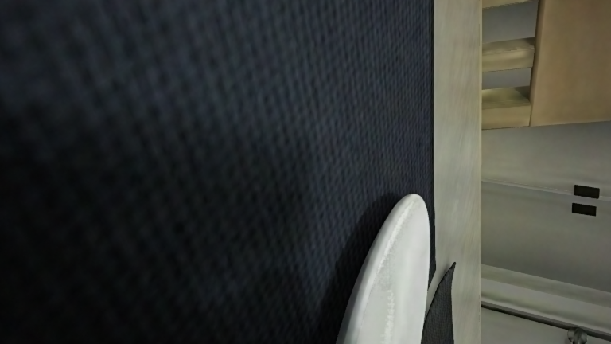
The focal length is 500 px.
(1) Between the spot at pixel (273, 1) and the small white plate located at (372, 300), how far is it (meters)? Just the number.
Solution: 0.121
(2) Which one is less deep in the scene, the small white plate located at (372, 300) or the spot at pixel (441, 266)?
Solution: small white plate located at (372, 300)
(3) The spot at pixel (82, 274) closer than 0.1 m to the lens?
Solution: Yes.
(4) Range to the spot at pixel (406, 87) (meters)? Just the number.
Solution: 0.209
(5) I want to know how far the spot at pixel (289, 30) is from the camera. In meters, please. Just the number.
Solution: 0.118
(6) Which one is more in the foreground, the spot at pixel (273, 1) or the spot at pixel (389, 36)?
Solution: spot at pixel (273, 1)
(7) What's the distance from my viewpoint to the spot at pixel (339, 107) (meters)? Just the number.
Solution: 0.151
